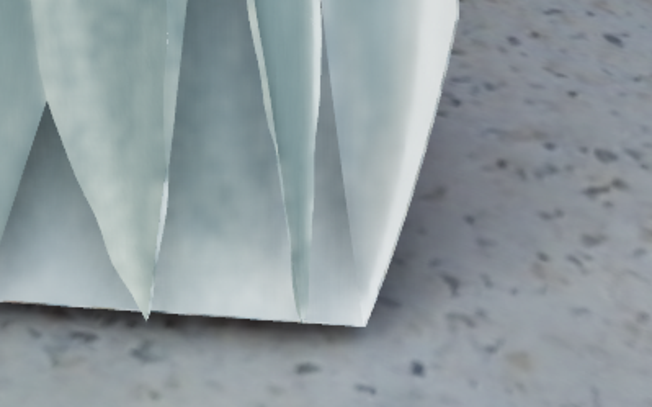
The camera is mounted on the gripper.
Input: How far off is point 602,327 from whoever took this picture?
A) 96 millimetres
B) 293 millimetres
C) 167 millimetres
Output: C) 167 millimetres
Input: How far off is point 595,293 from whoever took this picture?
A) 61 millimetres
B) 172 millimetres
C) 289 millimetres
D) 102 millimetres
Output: B) 172 millimetres
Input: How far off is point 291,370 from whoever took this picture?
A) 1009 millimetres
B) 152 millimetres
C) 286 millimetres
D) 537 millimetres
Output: B) 152 millimetres
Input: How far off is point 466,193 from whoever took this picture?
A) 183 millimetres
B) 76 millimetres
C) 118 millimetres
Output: A) 183 millimetres
